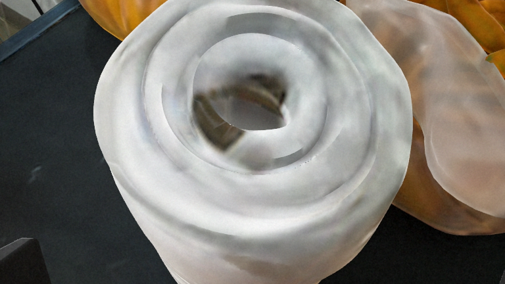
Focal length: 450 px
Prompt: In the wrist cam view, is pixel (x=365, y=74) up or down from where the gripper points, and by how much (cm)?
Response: Up 1.8 centimetres.

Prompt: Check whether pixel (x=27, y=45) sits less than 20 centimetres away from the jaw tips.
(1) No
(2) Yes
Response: 1

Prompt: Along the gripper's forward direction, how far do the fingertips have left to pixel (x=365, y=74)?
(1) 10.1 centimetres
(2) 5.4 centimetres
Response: 2

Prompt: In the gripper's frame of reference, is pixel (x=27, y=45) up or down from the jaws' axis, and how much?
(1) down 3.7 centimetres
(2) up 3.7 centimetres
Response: 1

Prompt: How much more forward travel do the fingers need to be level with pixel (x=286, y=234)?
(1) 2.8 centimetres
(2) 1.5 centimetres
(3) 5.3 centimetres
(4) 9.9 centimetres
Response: 2

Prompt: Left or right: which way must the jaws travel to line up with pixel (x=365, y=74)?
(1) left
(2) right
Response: 2

